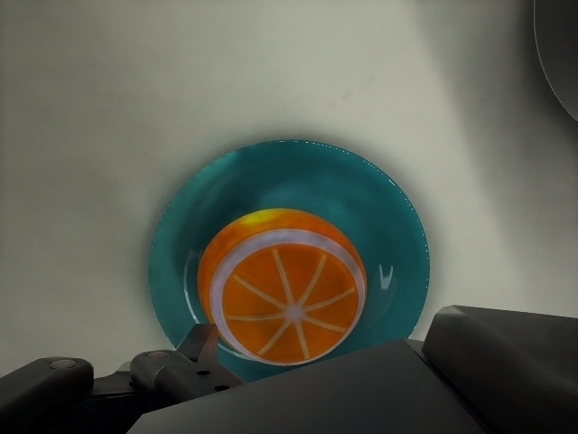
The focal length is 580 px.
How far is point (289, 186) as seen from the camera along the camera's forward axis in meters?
0.217

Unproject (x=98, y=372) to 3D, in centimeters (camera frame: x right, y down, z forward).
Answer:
(-7.7, 6.3, 23.6)

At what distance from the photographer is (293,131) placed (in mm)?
216

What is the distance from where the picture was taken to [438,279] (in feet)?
0.750

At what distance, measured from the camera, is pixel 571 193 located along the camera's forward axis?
0.222m

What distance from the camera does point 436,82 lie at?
212mm

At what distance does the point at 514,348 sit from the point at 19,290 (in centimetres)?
23.2

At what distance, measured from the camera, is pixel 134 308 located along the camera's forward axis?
0.230 metres

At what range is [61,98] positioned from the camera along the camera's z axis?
21.2 centimetres

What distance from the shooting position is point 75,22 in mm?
207

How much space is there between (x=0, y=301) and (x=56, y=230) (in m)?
0.038

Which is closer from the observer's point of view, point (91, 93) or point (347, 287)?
point (347, 287)

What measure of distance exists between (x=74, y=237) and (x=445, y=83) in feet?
0.494

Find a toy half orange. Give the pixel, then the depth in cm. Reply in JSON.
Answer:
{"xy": [308, 307], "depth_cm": 18.3}

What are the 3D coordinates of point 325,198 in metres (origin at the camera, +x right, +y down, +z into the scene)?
(0.014, -0.007, 0.219)

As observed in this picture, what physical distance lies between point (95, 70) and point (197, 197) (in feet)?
0.191

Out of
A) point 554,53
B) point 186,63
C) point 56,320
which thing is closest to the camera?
point 554,53

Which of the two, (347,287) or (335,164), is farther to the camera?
(335,164)
